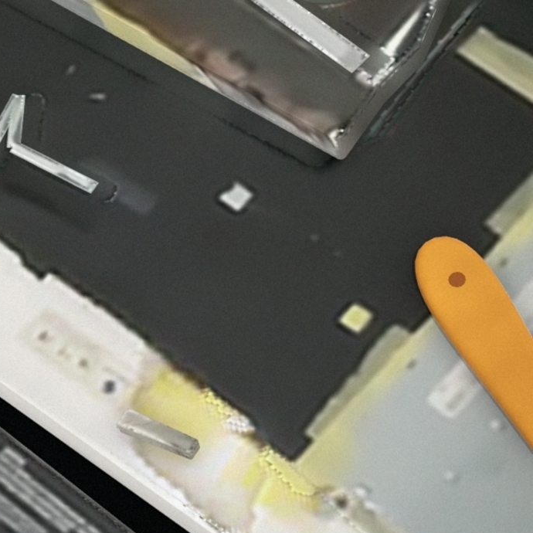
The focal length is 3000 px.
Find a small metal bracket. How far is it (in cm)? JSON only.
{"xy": [153, 428], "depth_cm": 76.8}
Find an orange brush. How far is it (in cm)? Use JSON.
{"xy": [473, 288], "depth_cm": 77.1}
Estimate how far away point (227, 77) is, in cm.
81.2
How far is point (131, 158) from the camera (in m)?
0.816
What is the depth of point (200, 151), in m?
0.813
